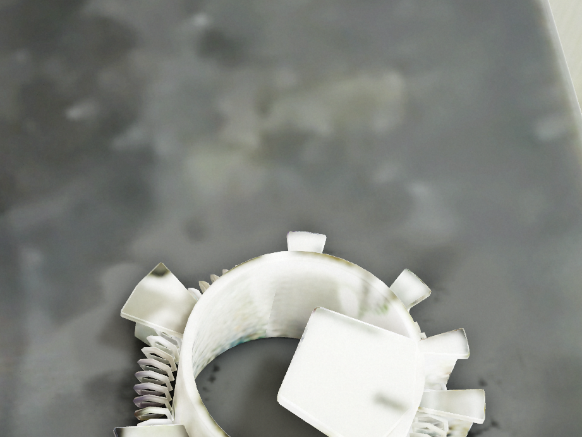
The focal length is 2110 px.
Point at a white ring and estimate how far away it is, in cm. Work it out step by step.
Location: (371, 392)
Edge pixels: (138, 364), (454, 364)
Apparent size = 454 - 138 = 316 px
Physical size: about 6.0 cm
Depth = focal length * physical size / apparent size = 2110 * 6.0 / 316 = 40.1 cm
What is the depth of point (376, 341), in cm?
39.3
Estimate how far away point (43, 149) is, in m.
0.449
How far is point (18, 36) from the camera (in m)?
0.462
